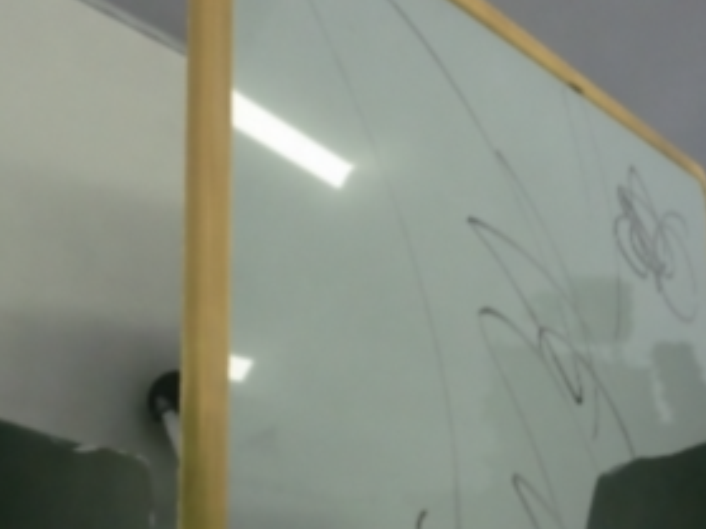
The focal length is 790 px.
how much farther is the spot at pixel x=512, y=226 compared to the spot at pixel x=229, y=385 That's about 8.2 centimeters.
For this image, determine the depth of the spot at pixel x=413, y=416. Maybe 15.7 centimeters.
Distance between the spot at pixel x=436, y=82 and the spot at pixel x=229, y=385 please Roughly 9.1 centimeters in a straight line.
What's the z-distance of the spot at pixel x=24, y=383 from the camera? The camera is 20.5 centimeters from the spot at pixel x=24, y=383.
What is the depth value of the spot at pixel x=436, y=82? About 17.7 centimeters.
